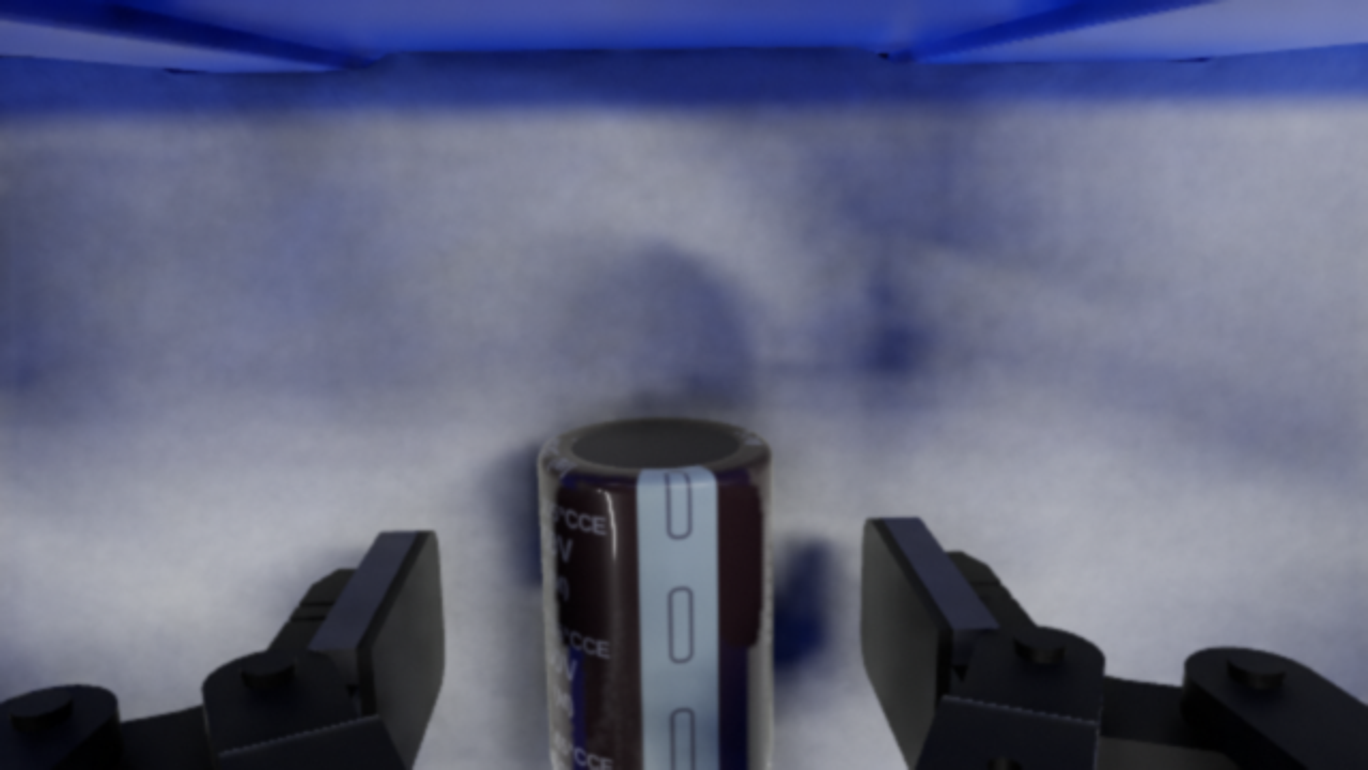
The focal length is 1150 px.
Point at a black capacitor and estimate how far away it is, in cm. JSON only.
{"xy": [674, 540], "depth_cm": 13.7}
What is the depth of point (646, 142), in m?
0.155
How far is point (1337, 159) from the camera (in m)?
0.159
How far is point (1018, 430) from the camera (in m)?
0.167
